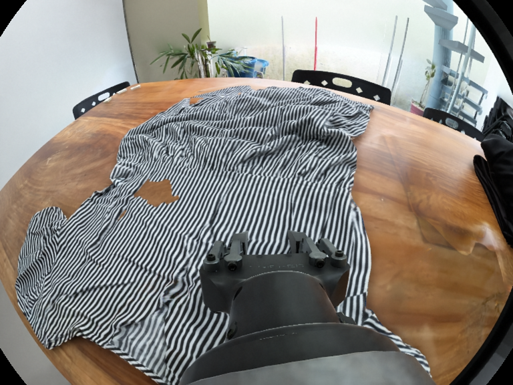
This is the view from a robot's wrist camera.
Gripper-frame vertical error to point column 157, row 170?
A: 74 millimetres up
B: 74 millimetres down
A
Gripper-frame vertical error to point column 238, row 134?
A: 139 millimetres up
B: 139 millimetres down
A
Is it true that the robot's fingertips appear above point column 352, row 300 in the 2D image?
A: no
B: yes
B
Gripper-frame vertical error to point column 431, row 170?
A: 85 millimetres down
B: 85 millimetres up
B
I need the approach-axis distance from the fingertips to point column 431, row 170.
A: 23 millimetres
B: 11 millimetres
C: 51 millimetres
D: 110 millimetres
D
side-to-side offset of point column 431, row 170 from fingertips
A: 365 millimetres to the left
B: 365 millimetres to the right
B
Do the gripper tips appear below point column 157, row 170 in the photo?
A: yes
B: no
A
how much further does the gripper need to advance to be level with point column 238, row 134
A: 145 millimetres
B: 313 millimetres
A
